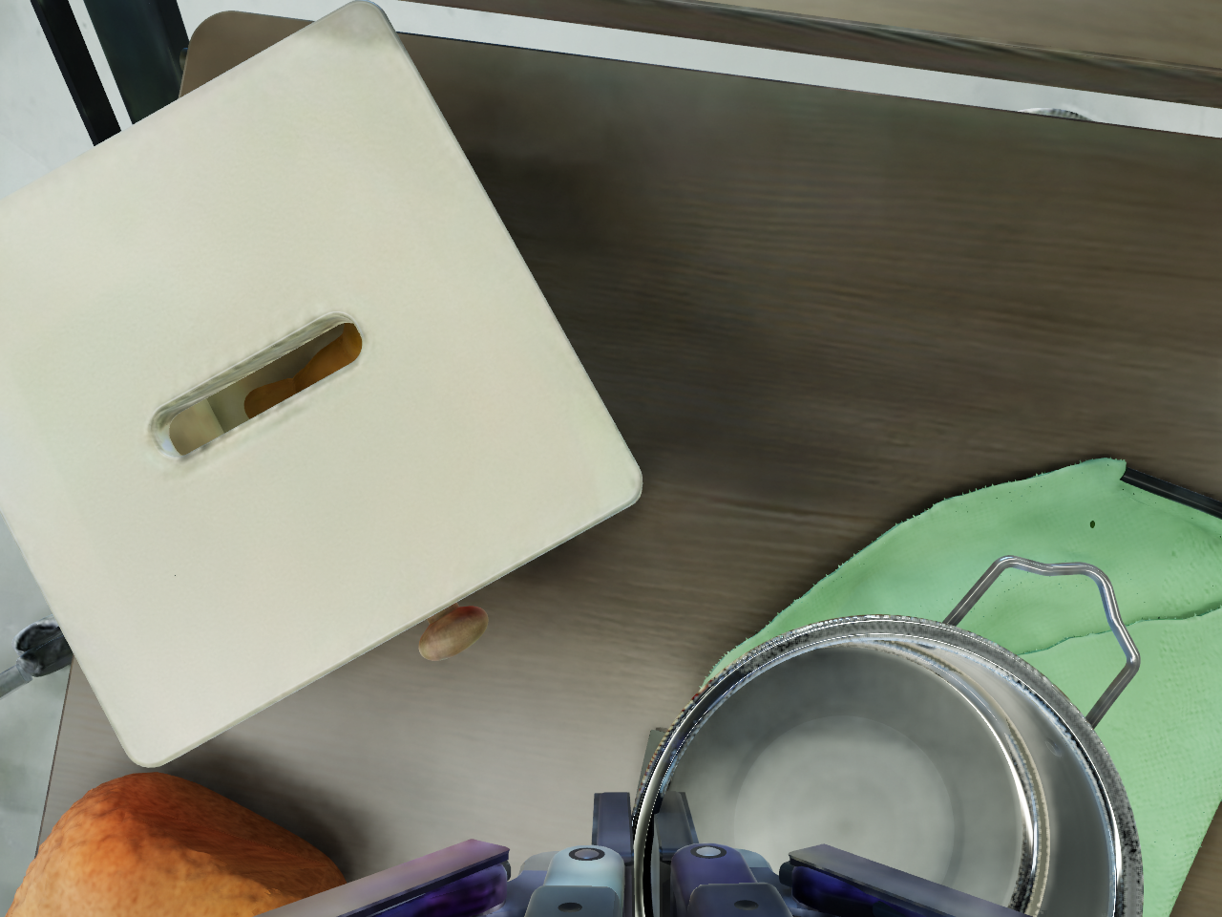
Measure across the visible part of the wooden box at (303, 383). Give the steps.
Physical size ≈ 14.8 cm
Edge pixels: (16, 544), (524, 260)
Apparent size = √((524 - 16)² + (544 - 260)²) = 582 px
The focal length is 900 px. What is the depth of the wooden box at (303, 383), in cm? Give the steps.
Depth = focal length · physical size / apparent size = 900 · 14.8 / 582 = 22.9 cm
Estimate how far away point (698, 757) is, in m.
0.20
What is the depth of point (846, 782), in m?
0.20
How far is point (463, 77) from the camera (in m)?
0.35
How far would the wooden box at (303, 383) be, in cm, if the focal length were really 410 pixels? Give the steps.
Depth = focal length · physical size / apparent size = 410 · 14.8 / 582 = 10.4 cm
